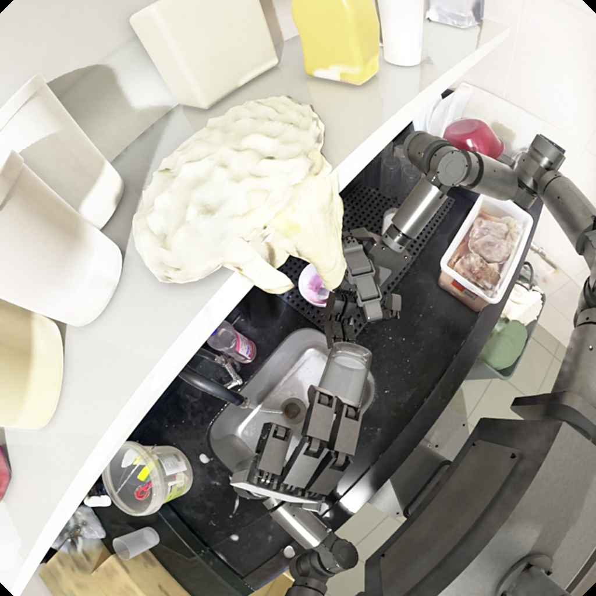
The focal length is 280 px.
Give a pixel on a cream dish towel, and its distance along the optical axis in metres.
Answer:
(288, 181), 0.190 metres

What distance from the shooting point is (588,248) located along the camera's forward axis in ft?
0.844

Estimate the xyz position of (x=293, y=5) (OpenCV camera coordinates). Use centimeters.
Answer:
(-0.5, -30.3, 18.2)

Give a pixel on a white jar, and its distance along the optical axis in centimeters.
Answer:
[403, 15], 19.2 centimeters

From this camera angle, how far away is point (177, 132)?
11.23 inches

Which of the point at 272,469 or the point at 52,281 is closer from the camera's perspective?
the point at 52,281

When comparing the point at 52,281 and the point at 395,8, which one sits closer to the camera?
the point at 52,281

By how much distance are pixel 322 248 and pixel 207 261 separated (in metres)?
0.096

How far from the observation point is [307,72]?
270 mm

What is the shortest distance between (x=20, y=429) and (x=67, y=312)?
0.594ft

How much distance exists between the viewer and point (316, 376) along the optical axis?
841 mm

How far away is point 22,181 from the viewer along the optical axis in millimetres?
108

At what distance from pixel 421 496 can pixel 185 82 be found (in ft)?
2.426

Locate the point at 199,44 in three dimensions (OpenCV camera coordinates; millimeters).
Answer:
(-110, -285, 216)

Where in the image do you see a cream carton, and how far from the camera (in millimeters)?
(202, 53), 227 millimeters

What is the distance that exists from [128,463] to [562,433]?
34.50 inches

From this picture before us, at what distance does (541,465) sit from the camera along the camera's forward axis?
161mm

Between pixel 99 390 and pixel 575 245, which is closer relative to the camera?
pixel 99 390

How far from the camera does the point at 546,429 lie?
188mm

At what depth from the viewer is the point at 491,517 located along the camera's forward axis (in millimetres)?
174
